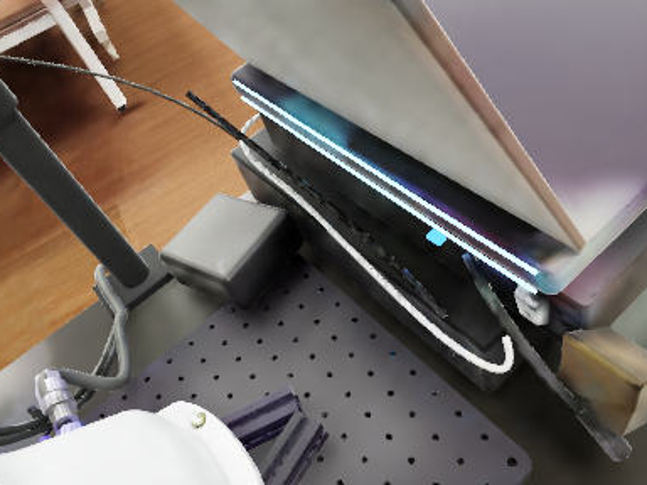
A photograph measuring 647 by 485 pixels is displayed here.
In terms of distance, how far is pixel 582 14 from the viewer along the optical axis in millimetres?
459

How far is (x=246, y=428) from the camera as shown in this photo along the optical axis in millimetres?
457

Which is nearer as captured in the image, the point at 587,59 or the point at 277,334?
the point at 587,59

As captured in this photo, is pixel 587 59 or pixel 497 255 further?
pixel 587 59

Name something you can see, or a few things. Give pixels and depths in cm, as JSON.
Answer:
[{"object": "dark rectangular box", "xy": [236, 261], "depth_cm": 53.5}]

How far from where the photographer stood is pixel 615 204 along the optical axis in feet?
1.106

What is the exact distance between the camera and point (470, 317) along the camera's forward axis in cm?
41.9

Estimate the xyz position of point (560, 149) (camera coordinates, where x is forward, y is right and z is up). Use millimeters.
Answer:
(376, 155, 61)

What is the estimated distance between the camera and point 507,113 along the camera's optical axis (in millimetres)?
411

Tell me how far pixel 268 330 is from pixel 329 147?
0.188 meters

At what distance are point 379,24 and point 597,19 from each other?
35.4cm

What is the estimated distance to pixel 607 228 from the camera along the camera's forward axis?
33.2 cm

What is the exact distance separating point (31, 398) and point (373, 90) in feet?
1.644

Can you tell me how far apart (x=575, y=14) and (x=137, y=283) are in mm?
490

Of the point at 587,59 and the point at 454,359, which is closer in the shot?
the point at 587,59

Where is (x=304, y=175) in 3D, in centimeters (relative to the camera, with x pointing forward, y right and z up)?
(56.8, -1.9, 6.6)

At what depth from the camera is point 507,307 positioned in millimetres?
416

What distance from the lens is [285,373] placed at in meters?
0.508
